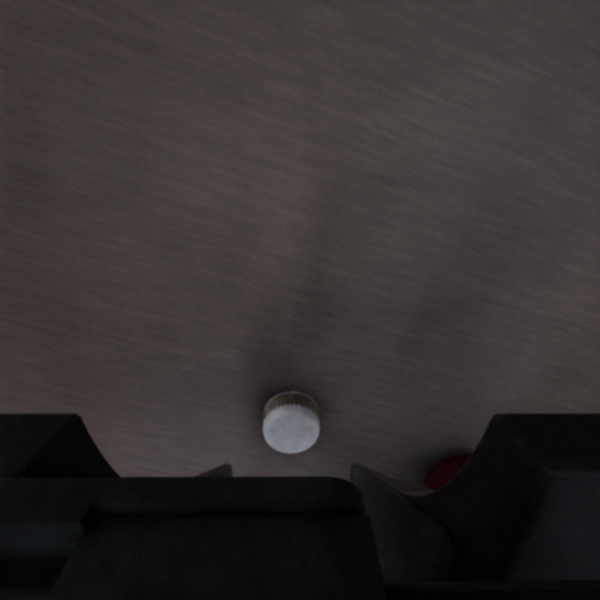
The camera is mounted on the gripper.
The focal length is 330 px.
**Question:** What depth does the camera see the surface at (x=179, y=283) at?
**Answer:** 15.4cm

**Question:** Which object lies further away from the lens, the surface at (x=368, y=498) or the surface at (x=247, y=415)?
**Answer:** The surface at (x=247, y=415)

**Question:** What distance is the surface at (x=126, y=66) from the camera at?
**Answer:** 12.1cm

**Question:** Work out how far the surface at (x=351, y=91) is from the camera's viewpoint.
**Answer:** 12.6cm

**Question:** Let me know whether the surface at (x=531, y=186) is farther from the camera than 33cm. Reply YES or NO.
**Answer:** NO

